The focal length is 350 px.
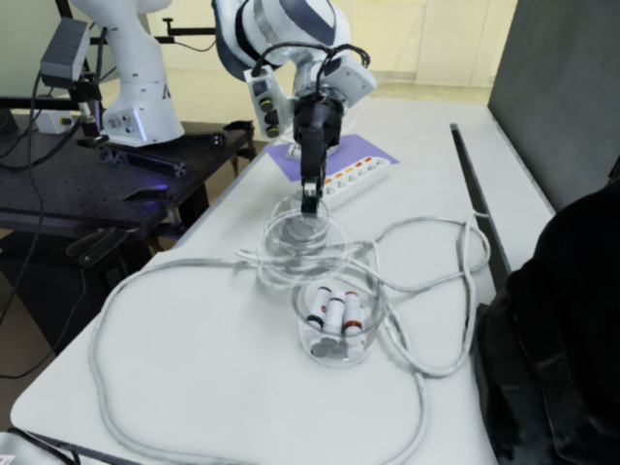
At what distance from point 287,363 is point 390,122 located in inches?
42.28

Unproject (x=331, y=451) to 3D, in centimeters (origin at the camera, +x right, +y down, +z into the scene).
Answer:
(2.3, 23.3, 37.6)

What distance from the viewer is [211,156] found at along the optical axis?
3.152 ft

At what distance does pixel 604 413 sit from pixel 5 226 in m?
0.98

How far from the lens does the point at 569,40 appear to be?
840 mm

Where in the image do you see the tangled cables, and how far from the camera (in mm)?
(469, 335), 484 mm

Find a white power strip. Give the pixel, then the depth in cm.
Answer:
(341, 185), 82.8 cm

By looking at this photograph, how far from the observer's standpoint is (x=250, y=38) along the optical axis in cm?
51.0

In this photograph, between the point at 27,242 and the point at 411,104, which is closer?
the point at 27,242

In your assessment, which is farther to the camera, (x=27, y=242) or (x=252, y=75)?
(x=27, y=242)

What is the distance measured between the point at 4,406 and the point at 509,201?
1.63m

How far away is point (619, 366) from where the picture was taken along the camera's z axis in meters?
0.29

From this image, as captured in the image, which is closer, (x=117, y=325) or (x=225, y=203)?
(x=117, y=325)

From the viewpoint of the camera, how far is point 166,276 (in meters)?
0.60

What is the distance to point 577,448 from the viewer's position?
0.29 meters

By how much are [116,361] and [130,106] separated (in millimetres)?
644

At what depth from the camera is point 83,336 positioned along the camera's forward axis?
500 millimetres

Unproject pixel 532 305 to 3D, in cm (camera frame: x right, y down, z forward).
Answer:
(24.7, 8.1, 39.3)

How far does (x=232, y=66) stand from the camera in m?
0.55
